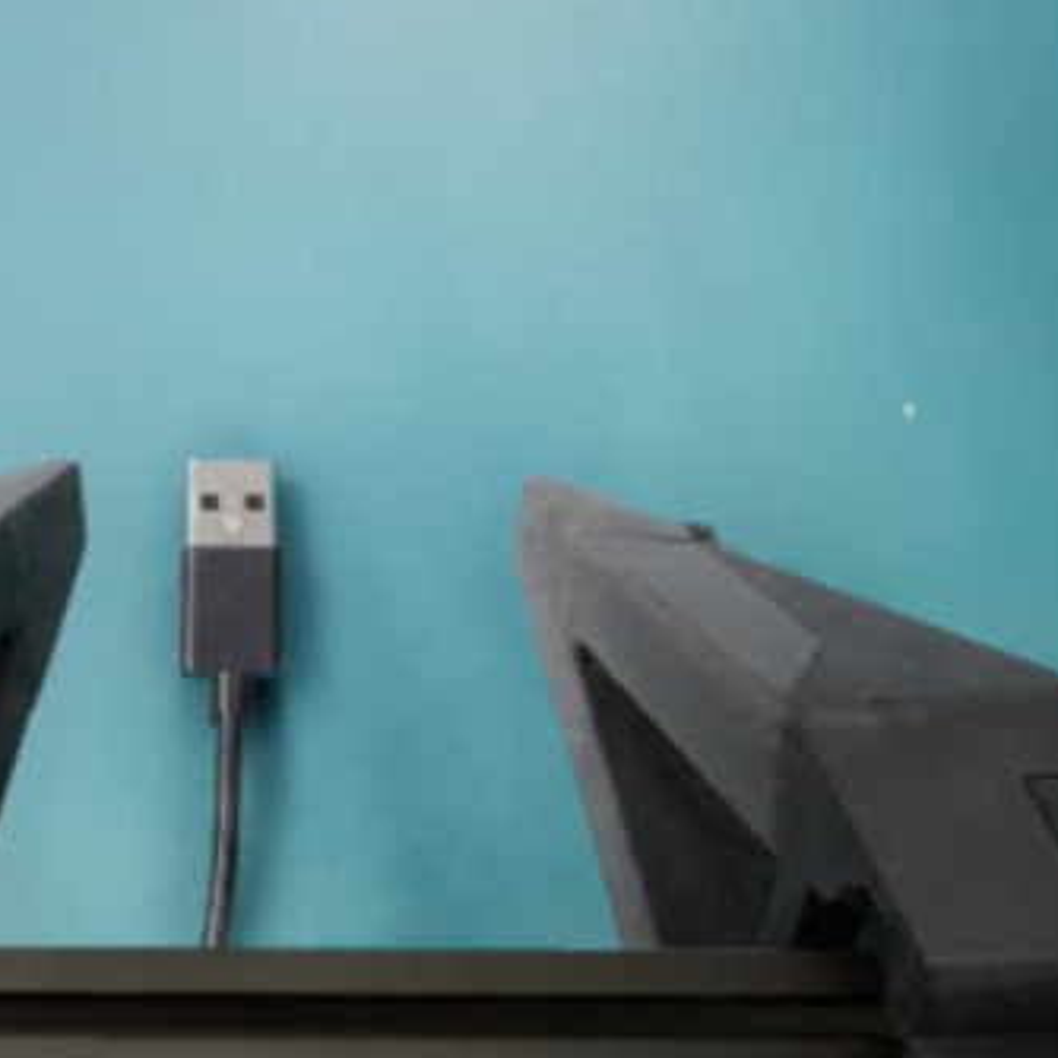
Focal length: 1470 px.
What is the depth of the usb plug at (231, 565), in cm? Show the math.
True span ≈ 3.5 cm
Edge pixels: (231, 460), (231, 708)
Span in the image = 708 - 460 = 248 px
Distance = focal length × true span / span in the image = 1470 × 3.5 / 248 = 20.7 cm
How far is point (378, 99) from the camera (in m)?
0.23
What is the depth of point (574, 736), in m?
0.15
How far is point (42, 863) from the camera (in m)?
0.20
